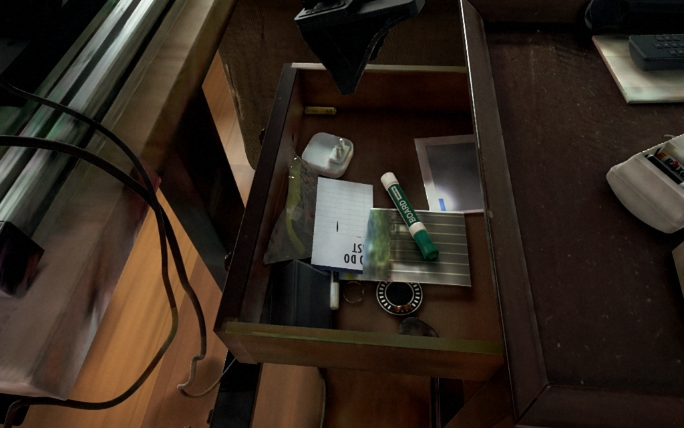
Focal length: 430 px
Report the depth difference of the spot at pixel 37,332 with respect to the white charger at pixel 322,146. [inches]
-11.4in
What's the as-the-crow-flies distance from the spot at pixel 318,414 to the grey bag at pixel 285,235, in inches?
23.6in
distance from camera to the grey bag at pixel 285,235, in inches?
18.5in
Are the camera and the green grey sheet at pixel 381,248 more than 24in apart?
No
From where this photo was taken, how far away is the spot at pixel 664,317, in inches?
12.9in
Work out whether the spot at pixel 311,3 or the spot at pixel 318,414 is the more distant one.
The spot at pixel 318,414
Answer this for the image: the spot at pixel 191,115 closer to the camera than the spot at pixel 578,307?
No
